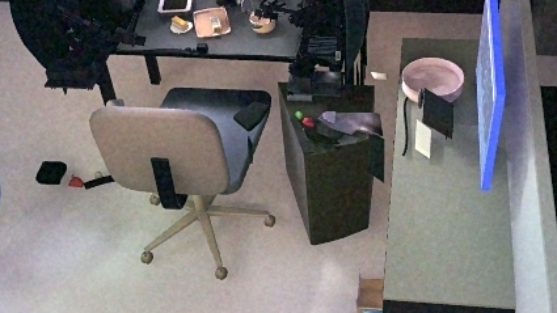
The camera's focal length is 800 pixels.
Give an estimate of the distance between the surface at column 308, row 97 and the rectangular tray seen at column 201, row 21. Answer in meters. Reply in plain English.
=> The actual distance between the surface at column 308, row 97 and the rectangular tray seen at column 201, row 21 is close to 0.63 metres.
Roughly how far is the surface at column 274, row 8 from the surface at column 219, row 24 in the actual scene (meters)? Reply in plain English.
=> A string stretched from the surface at column 274, row 8 to the surface at column 219, row 24 would measure 0.50 metres.
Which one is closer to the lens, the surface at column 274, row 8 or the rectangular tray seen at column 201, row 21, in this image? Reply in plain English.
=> Of the surface at column 274, row 8 and the rectangular tray seen at column 201, row 21, nearest the camera position is the surface at column 274, row 8.
